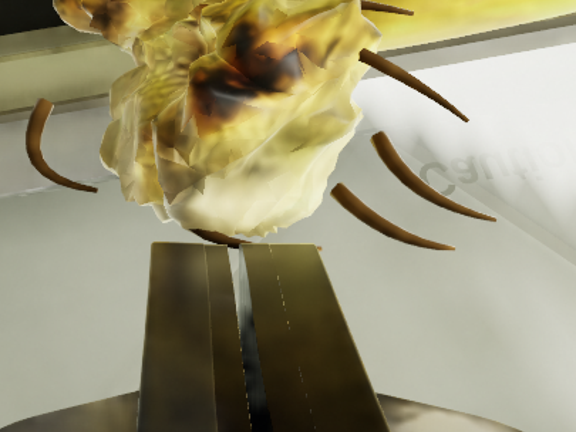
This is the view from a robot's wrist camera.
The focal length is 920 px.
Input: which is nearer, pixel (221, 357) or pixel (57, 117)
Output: Pixel (221, 357).
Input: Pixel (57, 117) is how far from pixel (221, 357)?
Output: 10.1cm.
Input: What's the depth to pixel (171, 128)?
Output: 8.2cm.
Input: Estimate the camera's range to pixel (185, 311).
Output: 7.0cm.
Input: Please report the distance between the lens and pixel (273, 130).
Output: 8.3cm.
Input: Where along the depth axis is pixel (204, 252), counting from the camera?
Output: 8.2cm.
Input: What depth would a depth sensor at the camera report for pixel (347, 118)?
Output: 8.9cm.
